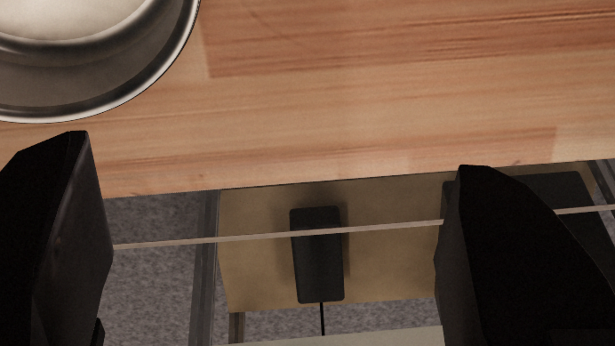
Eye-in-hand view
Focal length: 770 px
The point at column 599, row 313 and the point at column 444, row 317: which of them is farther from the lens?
the point at column 444, row 317
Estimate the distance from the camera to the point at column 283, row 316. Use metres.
1.181 m
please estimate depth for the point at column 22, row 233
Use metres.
0.096 m
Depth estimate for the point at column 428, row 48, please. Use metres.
0.242 m
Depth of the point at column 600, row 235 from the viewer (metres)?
0.809 m
